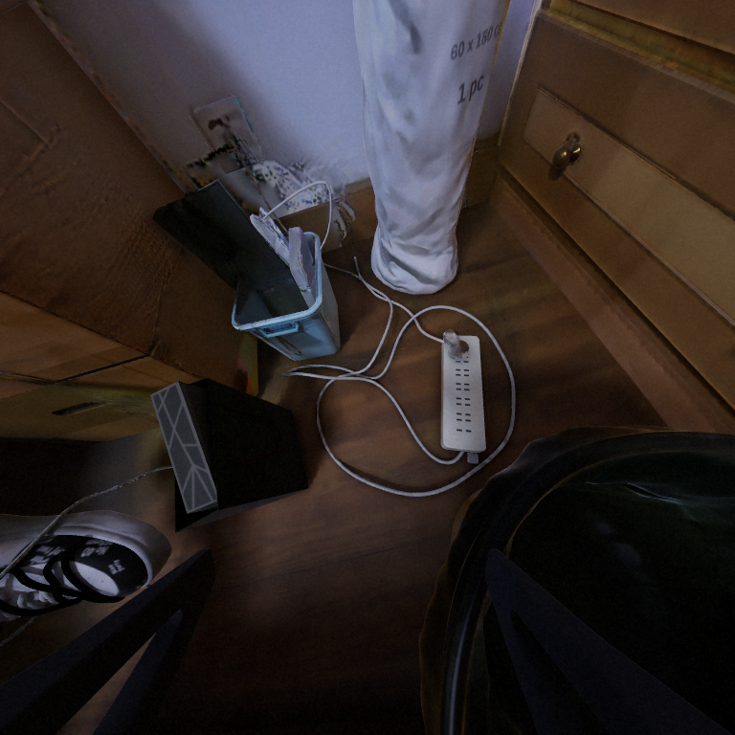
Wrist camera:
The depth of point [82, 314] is 23.7 cm.
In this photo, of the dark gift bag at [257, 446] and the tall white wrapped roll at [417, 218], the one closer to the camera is the dark gift bag.
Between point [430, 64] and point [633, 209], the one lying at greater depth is point [633, 209].
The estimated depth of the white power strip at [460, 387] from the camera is 41.0 cm.
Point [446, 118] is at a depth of 26.2 cm.
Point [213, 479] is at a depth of 23.7 cm.
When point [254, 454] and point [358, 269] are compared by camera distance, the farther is point [358, 269].
